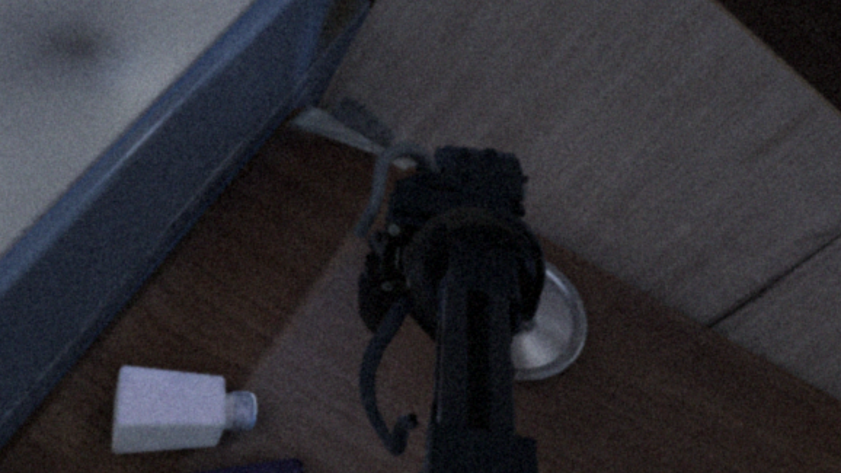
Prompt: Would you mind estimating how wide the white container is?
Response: Approx. 0.041 meters

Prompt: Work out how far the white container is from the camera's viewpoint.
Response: Approx. 0.633 meters

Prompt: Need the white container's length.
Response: Approx. 0.076 meters

